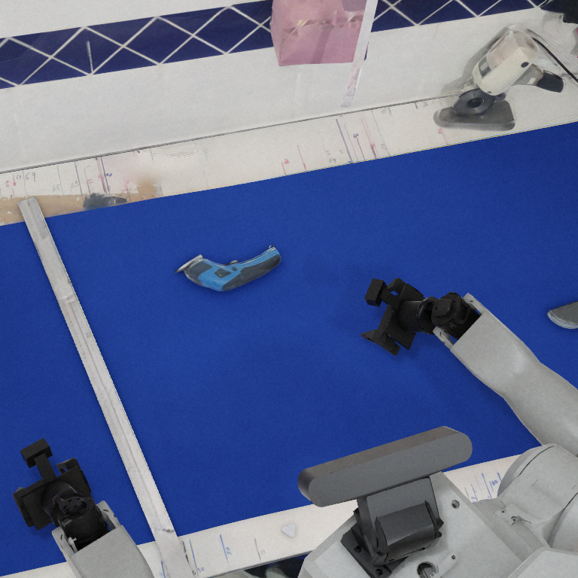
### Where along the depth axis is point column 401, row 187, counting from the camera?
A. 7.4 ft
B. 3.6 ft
A

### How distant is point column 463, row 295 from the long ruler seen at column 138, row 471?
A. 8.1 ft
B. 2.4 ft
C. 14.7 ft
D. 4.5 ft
B

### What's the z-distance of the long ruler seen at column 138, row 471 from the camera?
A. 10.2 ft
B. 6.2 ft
B

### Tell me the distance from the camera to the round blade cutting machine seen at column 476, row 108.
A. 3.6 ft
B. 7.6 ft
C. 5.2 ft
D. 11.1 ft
B

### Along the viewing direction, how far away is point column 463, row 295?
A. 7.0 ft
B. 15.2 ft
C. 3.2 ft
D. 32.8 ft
A

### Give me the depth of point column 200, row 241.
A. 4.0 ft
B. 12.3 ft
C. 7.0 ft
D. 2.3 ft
C

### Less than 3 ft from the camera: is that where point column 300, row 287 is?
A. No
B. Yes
A

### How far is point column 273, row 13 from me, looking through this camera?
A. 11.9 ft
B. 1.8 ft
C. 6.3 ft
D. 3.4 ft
C

